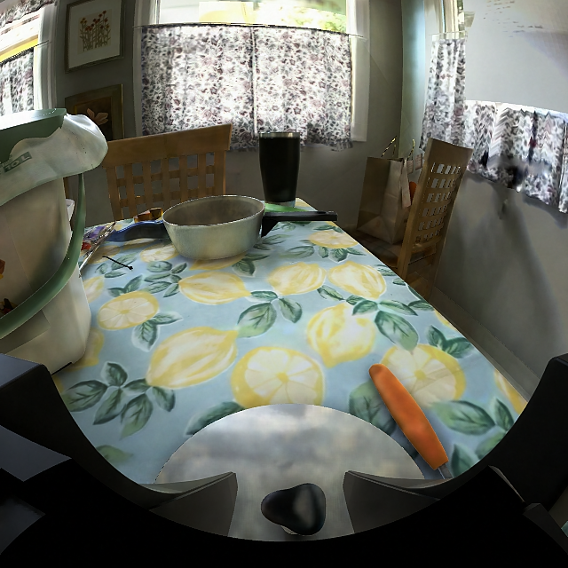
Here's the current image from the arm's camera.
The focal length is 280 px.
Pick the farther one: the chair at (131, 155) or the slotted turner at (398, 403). That's the chair.
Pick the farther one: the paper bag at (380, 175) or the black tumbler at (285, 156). That's the paper bag.
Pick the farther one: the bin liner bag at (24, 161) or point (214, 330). That's point (214, 330).
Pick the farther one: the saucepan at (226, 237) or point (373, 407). That's the saucepan at (226, 237).
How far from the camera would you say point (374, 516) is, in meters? Depth: 0.064 meters.
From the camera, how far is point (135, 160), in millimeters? Somewhere near 724 millimeters.
